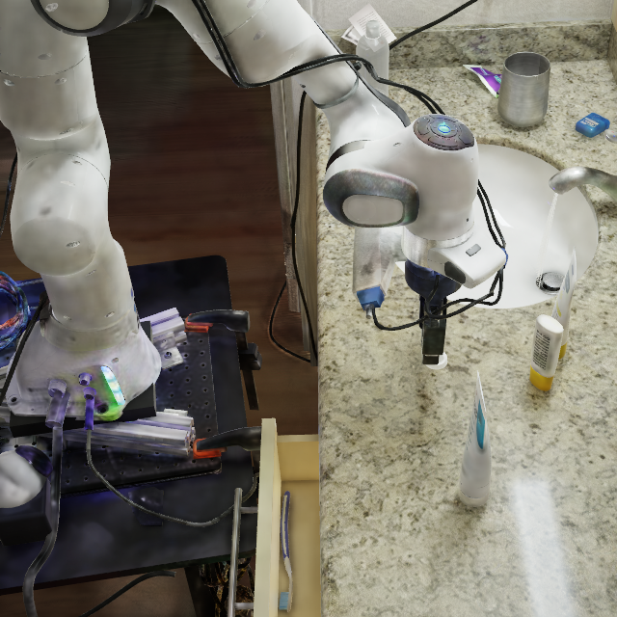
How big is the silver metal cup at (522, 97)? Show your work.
Physical size ≈ 12.8 cm
Endpoints: (520, 127), (527, 52)
Size in pixels = √((527 − 520)² + (127 − 52)²) = 75 px
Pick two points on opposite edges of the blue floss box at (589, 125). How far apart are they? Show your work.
Physical size ≈ 5.2 cm
Endpoints: (579, 132), (604, 117)
Size in pixels = √((604 − 579)² + (132 − 117)²) = 29 px
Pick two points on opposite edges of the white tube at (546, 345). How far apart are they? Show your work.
Physical size ≈ 3.8 cm
Endpoints: (532, 343), (560, 348)
Size in pixels = √((560 − 532)² + (348 − 343)²) = 28 px
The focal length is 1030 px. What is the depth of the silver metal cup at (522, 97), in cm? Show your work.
Distance from the camera = focal length × physical size ÷ size in pixels = 1030 × 12.8 ÷ 75 = 175.8 cm
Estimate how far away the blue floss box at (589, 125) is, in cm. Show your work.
Distance from the camera = focal length × physical size ÷ size in pixels = 1030 × 5.2 ÷ 29 = 184.7 cm
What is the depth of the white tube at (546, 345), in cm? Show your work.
Distance from the camera = focal length × physical size ÷ size in pixels = 1030 × 3.8 ÷ 28 = 139.8 cm
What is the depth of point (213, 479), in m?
1.444
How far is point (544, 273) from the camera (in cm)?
176.8
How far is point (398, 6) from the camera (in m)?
1.891
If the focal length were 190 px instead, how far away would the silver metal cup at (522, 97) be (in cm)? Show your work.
Distance from the camera = focal length × physical size ÷ size in pixels = 190 × 12.8 ÷ 75 = 32.4 cm
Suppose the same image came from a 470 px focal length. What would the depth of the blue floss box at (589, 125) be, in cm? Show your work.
Distance from the camera = focal length × physical size ÷ size in pixels = 470 × 5.2 ÷ 29 = 84.3 cm
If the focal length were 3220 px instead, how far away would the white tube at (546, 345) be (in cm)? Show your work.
Distance from the camera = focal length × physical size ÷ size in pixels = 3220 × 3.8 ÷ 28 = 437.0 cm
